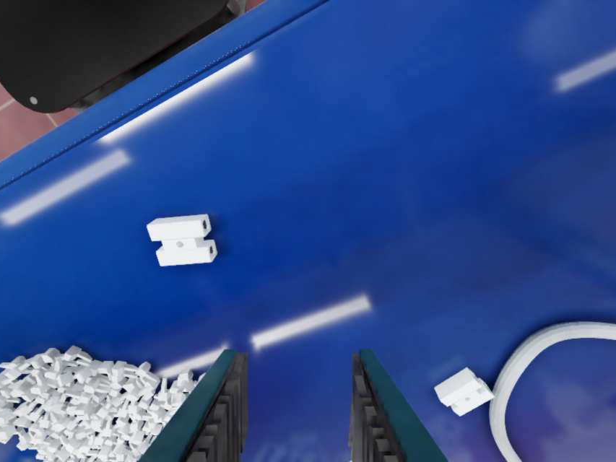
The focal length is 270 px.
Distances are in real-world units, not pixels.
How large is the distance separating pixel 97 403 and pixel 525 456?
249 mm

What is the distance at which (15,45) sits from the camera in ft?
1.472

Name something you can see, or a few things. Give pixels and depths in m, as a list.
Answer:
- white h-shaped block (457, 390): 0.131 m

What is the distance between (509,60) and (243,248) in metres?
0.110

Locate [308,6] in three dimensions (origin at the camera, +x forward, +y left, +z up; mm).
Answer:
(79, 0, 67)

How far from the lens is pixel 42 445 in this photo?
147 mm

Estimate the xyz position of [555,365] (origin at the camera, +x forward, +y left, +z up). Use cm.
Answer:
(13.6, -12.4, -6.7)

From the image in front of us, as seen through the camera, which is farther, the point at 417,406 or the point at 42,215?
the point at 417,406

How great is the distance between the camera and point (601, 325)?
11.8 cm

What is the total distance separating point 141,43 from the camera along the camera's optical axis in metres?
0.451

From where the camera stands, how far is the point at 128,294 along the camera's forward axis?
0.383 feet

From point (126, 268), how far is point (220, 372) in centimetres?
7.4

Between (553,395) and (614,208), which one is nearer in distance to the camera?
(614,208)

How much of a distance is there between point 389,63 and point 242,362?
99 millimetres

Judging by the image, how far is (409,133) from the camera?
9.2 cm

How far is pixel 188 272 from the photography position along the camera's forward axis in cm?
11.3

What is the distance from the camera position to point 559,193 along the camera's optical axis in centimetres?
10.1
